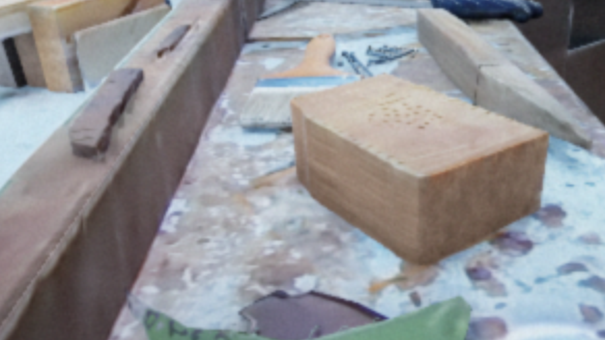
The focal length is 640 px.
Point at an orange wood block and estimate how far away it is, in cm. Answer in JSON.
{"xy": [473, 173], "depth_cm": 24.9}
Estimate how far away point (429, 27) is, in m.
0.486
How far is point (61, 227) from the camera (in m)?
0.194
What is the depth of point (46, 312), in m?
0.178
